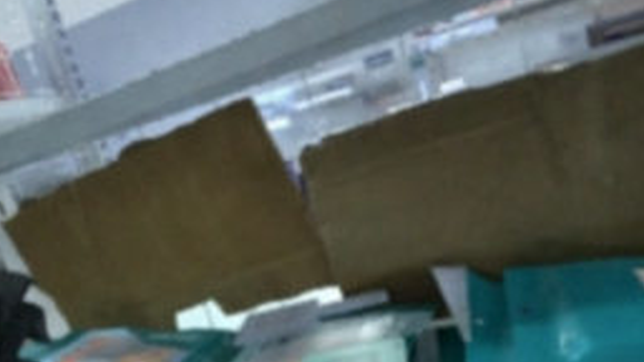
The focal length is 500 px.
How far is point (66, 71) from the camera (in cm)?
100.7
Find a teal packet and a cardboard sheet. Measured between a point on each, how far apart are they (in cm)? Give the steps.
Teal packet: pixel (96, 353), depth ≈ 58.9 cm
Cardboard sheet: pixel (167, 219), depth ≈ 64.0 cm
Gap across the image ≈ 17.1 cm
Depth gap = 64.0 - 58.9 = 5.1 cm
Distance = √(gap across the image² + depth gap²) = √(17.1² + 5.1²) = 17.8 cm
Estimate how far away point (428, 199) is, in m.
0.538
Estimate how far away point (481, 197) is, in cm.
52.3
